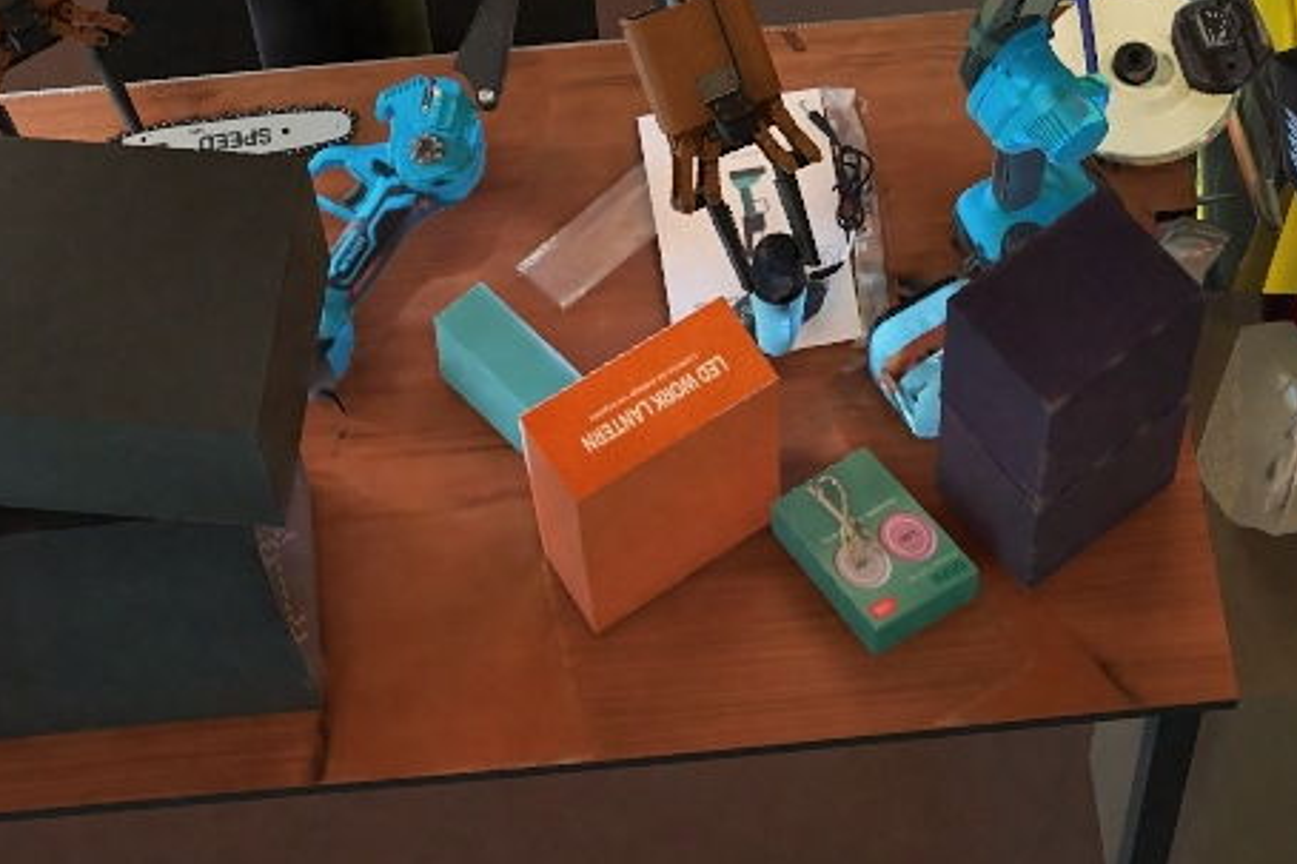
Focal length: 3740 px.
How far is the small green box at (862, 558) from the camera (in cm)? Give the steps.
True size ≈ 9.2 cm
Opposite edges: (821, 593), (923, 509)
Size in pixels = √((923 − 821)² + (593 − 509)²) = 132 px
Distance from the camera = focal length × true size / size in pixels = 3740 × 9.2 / 132 = 260.7 cm
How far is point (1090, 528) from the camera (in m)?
2.605
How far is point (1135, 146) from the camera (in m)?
2.780
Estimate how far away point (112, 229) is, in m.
2.257
